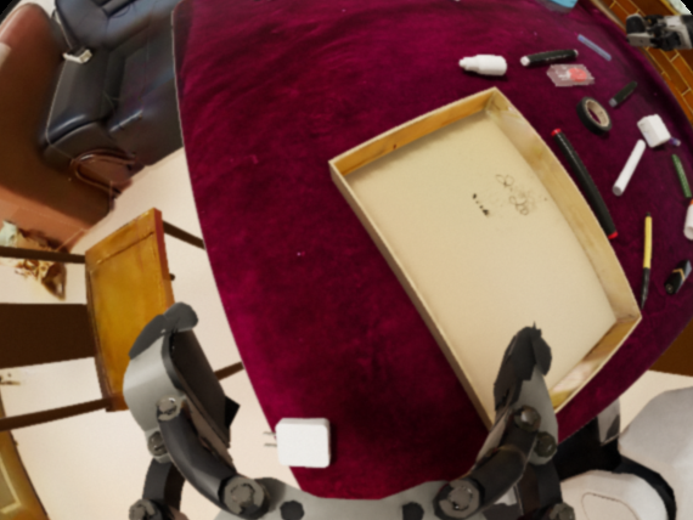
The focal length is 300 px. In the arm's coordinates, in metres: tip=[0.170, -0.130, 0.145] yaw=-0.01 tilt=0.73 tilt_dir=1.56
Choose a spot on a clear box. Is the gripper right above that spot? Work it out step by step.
Clear box: at (559, 79)
Going straight down, the gripper lands at: (359, 316)
Offset right in the picture ≈ 0.291 m
Offset up in the picture ≈ 0.311 m
Picture right, in the arm's axes = (cos(yaw), sin(yaw)) = (cos(-0.01), sin(-0.01)) = (1.000, -0.010)
Picture up, in the arm's axes = (-sin(yaw), cos(yaw)) = (0.010, 1.000)
Move = offset right * picture right + offset up * picture up = 0.291 * (1.000, -0.010) + 0.311 * (0.010, 1.000) = (0.294, 0.308) m
New position = tip + move = (0.170, -0.130) + (0.294, 0.308) = (0.464, 0.178) m
Length of the move = sqrt(0.294^2 + 0.308^2) = 0.426 m
Lined up (within 0.02 m)? 0.426 >= 0.02, so no
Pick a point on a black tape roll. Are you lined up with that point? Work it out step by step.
Black tape roll: at (598, 129)
Going straight down, the gripper lands at: (359, 316)
Offset right in the picture ≈ 0.332 m
Offset up in the picture ≈ 0.232 m
Picture right, in the arm's axes = (cos(yaw), sin(yaw)) = (cos(-0.01), sin(-0.01)) = (1.000, -0.010)
Picture up, in the arm's axes = (-sin(yaw), cos(yaw)) = (0.010, 1.000)
Move = offset right * picture right + offset up * picture up = 0.332 * (1.000, -0.010) + 0.232 * (0.010, 1.000) = (0.334, 0.229) m
New position = tip + move = (0.170, -0.130) + (0.334, 0.229) = (0.504, 0.099) m
Length of the move = sqrt(0.334^2 + 0.229^2) = 0.405 m
Lined up (within 0.02 m)? 0.405 >= 0.02, so no
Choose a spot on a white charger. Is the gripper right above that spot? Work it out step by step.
White charger: at (294, 433)
Going straight down, the gripper lands at: (359, 316)
Offset right in the picture ≈ -0.057 m
Offset up in the picture ≈ -0.105 m
Picture right, in the arm's axes = (cos(yaw), sin(yaw)) = (cos(-0.01), sin(-0.01)) = (1.000, -0.010)
Picture up, in the arm's axes = (-sin(yaw), cos(yaw)) = (0.010, 1.000)
Move = offset right * picture right + offset up * picture up = -0.057 * (1.000, -0.010) + (-0.105) * (0.010, 1.000) = (-0.058, -0.104) m
New position = tip + move = (0.170, -0.130) + (-0.058, -0.104) = (0.112, -0.234) m
Length of the move = sqrt((-0.058)^2 + (-0.104)^2) = 0.119 m
Lined up (within 0.02 m)? 0.119 >= 0.02, so no
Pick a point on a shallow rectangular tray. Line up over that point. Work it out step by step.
Shallow rectangular tray: at (455, 216)
Going straight down, the gripper lands at: (359, 316)
Offset right in the picture ≈ 0.095 m
Offset up in the picture ≈ 0.094 m
Picture right, in the arm's axes = (cos(yaw), sin(yaw)) = (cos(-0.01), sin(-0.01)) = (1.000, -0.010)
Picture up, in the arm's axes = (-sin(yaw), cos(yaw)) = (0.010, 1.000)
Move = offset right * picture right + offset up * picture up = 0.095 * (1.000, -0.010) + 0.094 * (0.010, 1.000) = (0.096, 0.093) m
New position = tip + move = (0.170, -0.130) + (0.096, 0.093) = (0.266, -0.037) m
Length of the move = sqrt(0.096^2 + 0.093^2) = 0.134 m
Lined up before moving (within 0.02 m)? 0.134 >= 0.02, so no
